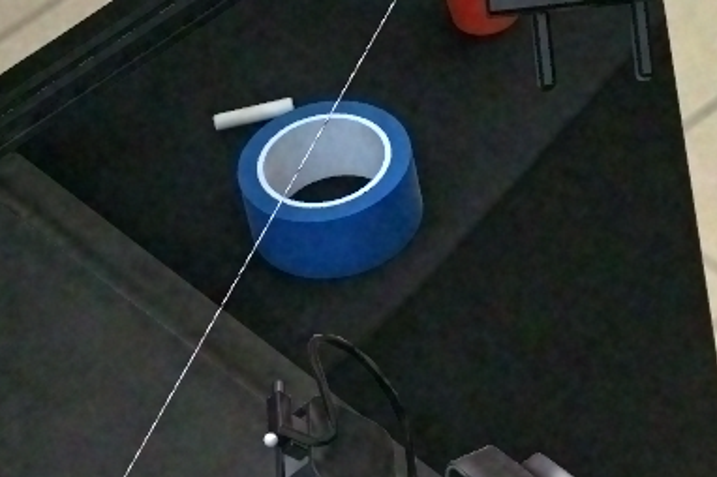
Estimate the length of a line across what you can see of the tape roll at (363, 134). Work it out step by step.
Physical size ≈ 10.0 cm
Edge pixels: (246, 210), (414, 168)
Apparent size = √((414 - 246)² + (210 - 168)²) = 173 px
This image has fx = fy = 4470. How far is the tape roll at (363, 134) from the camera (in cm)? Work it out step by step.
Depth = focal length · physical size / apparent size = 4470 · 10.0 / 173 = 258.4 cm
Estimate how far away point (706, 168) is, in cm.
341.8
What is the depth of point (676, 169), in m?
2.774
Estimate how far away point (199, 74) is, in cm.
272.9
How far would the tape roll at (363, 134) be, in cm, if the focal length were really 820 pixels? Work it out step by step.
Depth = focal length · physical size / apparent size = 820 · 10.0 / 173 = 47.4 cm
